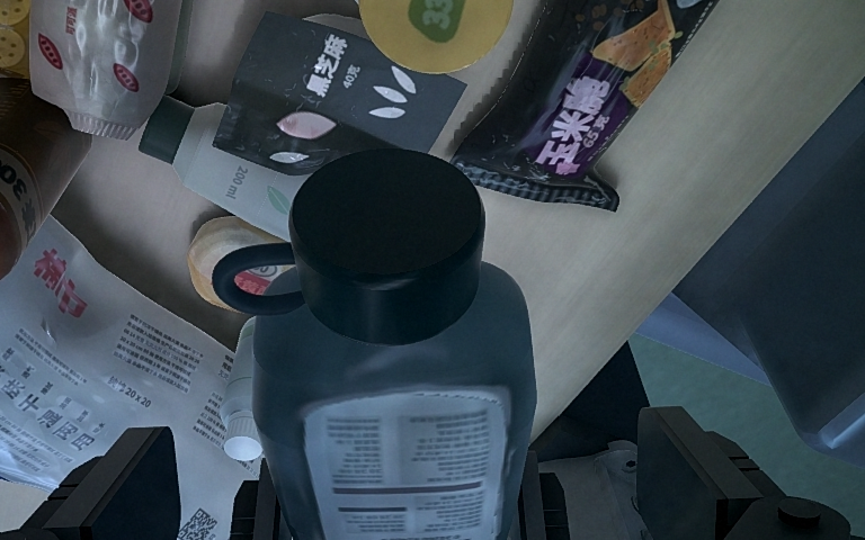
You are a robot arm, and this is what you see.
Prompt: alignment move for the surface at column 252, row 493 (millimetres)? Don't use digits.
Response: Forty-two millimetres to the left and thirty-eight millimetres down

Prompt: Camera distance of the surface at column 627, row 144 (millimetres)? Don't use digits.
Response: Four hundred sixty-five millimetres

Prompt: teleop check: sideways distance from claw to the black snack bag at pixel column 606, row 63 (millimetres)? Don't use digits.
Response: One hundred one millimetres to the right

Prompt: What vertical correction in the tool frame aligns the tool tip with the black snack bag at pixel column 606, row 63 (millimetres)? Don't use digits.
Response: Eighty-five millimetres up

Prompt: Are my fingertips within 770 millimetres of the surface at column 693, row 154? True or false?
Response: True

